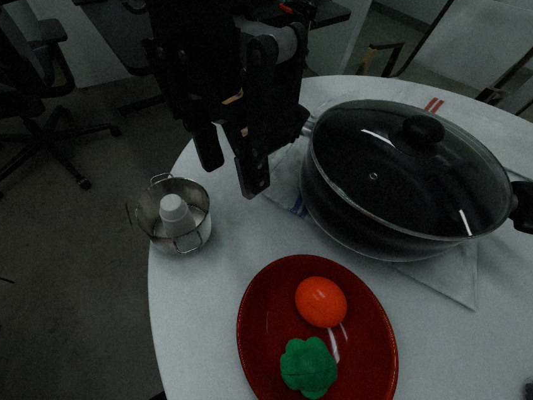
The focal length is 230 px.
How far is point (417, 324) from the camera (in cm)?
28.9
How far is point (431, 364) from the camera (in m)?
0.266
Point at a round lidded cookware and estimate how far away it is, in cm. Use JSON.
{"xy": [409, 168], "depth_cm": 26.3}
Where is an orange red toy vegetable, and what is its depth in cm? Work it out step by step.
Pixel: (325, 311)
Edges: (304, 318), (337, 285)
Span in pixels = sqrt((337 - 304)^2 + (318 - 285)^2) = 47 px
Actual span: about 5.3 cm
Depth = focal length * actual span / span in pixels = 230 * 5.3 / 47 = 25.9 cm
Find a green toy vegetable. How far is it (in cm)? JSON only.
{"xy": [313, 373], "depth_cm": 20.7}
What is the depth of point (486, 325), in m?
0.291
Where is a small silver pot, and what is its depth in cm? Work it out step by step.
Pixel: (180, 187)
Edges: (142, 193), (209, 236)
Span in pixels = sqrt((209 - 142)^2 + (236 - 193)^2) = 80 px
Actual span: about 10.7 cm
Depth = focal length * actual span / span in pixels = 230 * 10.7 / 80 = 30.8 cm
